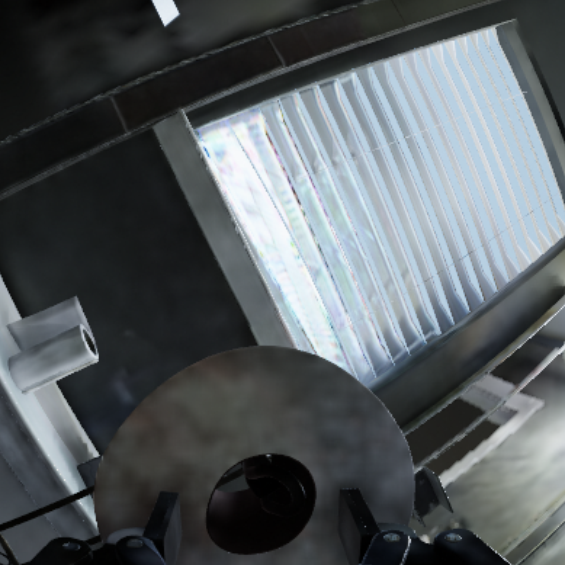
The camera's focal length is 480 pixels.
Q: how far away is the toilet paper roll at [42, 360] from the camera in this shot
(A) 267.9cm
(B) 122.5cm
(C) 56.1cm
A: (C) 56.1cm
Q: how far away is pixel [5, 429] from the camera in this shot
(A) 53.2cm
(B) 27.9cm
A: (A) 53.2cm
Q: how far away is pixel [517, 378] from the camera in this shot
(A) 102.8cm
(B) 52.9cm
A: (A) 102.8cm
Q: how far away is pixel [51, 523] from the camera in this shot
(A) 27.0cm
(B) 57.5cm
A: (B) 57.5cm
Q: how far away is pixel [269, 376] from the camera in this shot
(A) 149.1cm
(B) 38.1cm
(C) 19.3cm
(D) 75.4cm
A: (C) 19.3cm
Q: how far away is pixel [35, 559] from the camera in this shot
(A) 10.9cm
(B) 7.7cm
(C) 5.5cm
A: (A) 10.9cm
